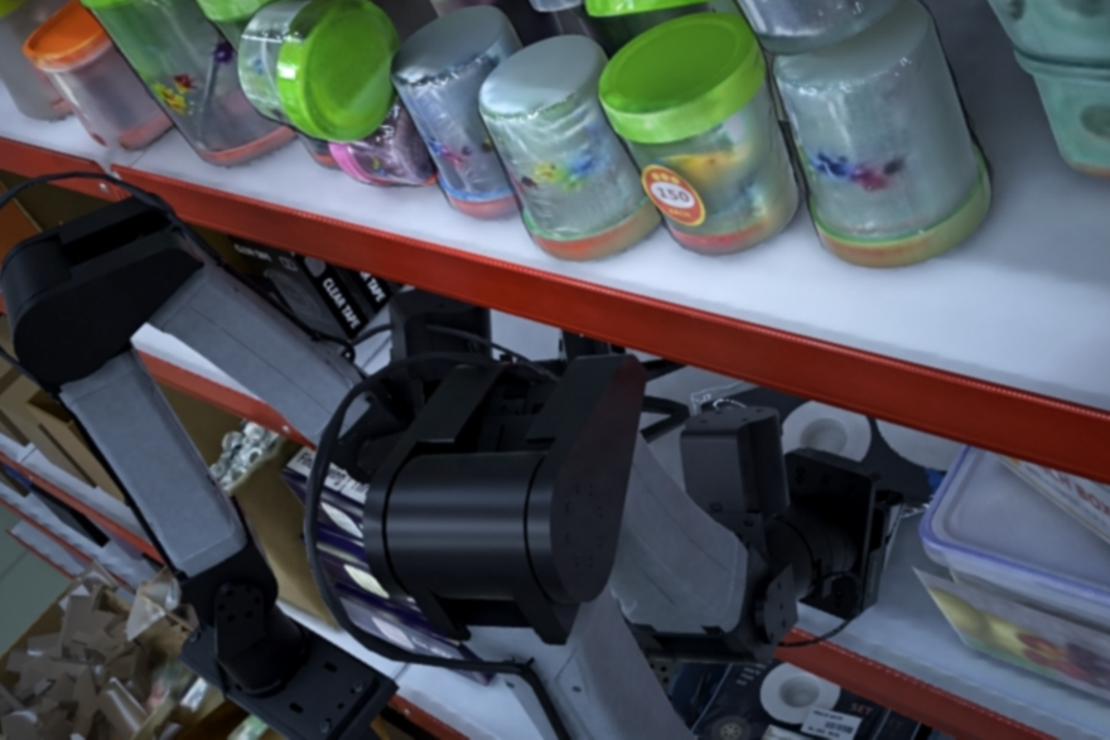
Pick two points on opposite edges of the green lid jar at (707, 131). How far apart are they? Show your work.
Actual size ≈ 13.0 cm
Edge pixels: (655, 26), (763, 243)
Size in pixels = √((763 - 655)² + (243 - 26)²) = 242 px
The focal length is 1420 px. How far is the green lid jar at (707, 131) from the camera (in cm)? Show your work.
Depth = focal length × actual size / size in pixels = 1420 × 13.0 / 242 = 76.3 cm
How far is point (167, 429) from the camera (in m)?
0.969
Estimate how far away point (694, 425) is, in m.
0.850
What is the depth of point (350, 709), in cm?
106.3
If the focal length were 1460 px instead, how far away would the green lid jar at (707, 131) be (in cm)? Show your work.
Depth = focal length × actual size / size in pixels = 1460 × 13.0 / 242 = 78.4 cm
